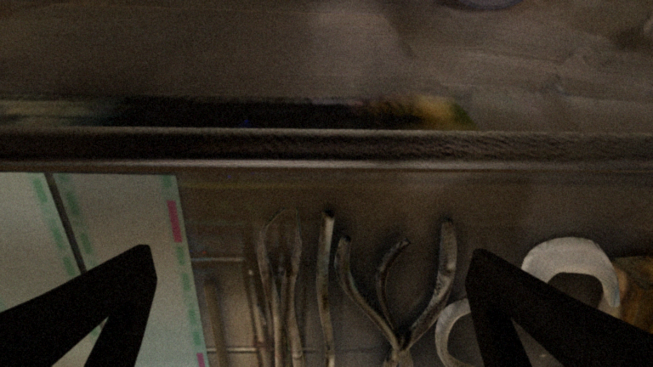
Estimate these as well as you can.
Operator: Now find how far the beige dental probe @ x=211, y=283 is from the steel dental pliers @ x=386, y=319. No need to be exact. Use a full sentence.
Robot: The real-world distance between the steel dental pliers @ x=386, y=319 and the beige dental probe @ x=211, y=283 is approximately 9 cm.
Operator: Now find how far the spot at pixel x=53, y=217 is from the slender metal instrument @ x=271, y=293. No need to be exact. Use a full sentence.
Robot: The real-world distance between the slender metal instrument @ x=271, y=293 and the spot at pixel x=53, y=217 is approximately 10 cm.
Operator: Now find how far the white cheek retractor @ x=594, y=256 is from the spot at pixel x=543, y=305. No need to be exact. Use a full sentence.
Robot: The real-world distance between the spot at pixel x=543, y=305 and the white cheek retractor @ x=594, y=256 is approximately 13 cm.
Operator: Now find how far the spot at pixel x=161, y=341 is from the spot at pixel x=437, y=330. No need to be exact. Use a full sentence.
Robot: The real-world distance between the spot at pixel x=437, y=330 and the spot at pixel x=161, y=341 is approximately 15 cm.
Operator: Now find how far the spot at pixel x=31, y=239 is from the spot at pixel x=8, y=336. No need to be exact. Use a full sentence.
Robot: The real-world distance between the spot at pixel x=8, y=336 and the spot at pixel x=31, y=239 is approximately 15 cm.
